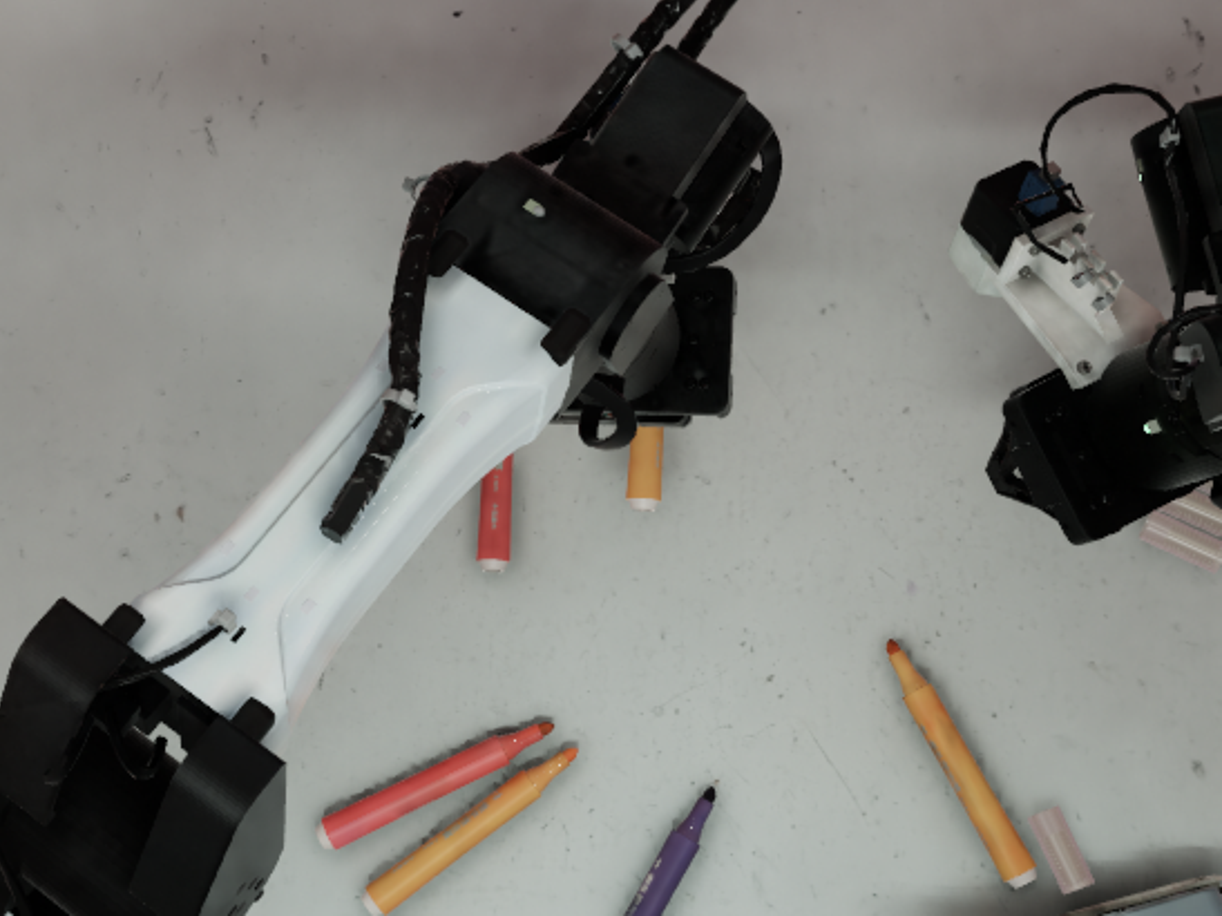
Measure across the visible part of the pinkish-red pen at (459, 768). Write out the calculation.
Real span ~ 12.2 cm
Endpoints: (319, 839), (550, 723)
Span in pixels = sqrt((550 - 319)**2 + (839 - 723)**2) = 258 px
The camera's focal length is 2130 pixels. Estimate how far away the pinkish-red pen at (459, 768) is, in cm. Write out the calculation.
Depth = focal length * real span / span in pixels = 2130 * 12.2 / 258 = 100.7 cm
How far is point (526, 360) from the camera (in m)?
0.723
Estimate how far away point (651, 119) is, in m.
0.805
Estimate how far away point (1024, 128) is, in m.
1.053
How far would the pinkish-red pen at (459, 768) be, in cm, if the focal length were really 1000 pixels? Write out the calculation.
Depth = focal length * real span / span in pixels = 1000 * 12.2 / 258 = 47.3 cm
